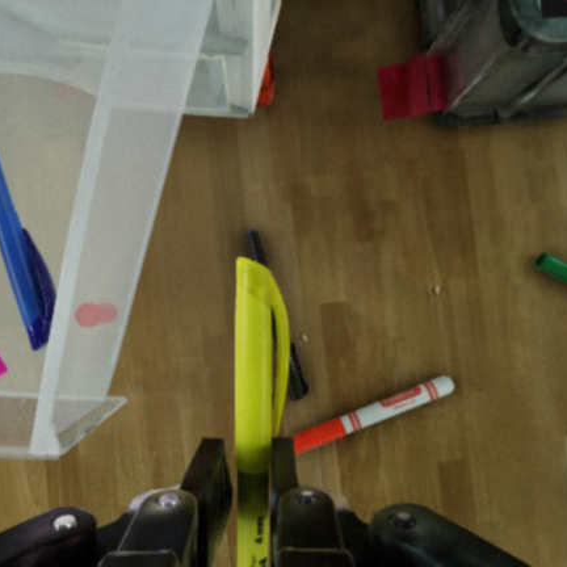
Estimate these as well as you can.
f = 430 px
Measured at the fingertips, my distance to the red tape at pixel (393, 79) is 33.4 centimeters.
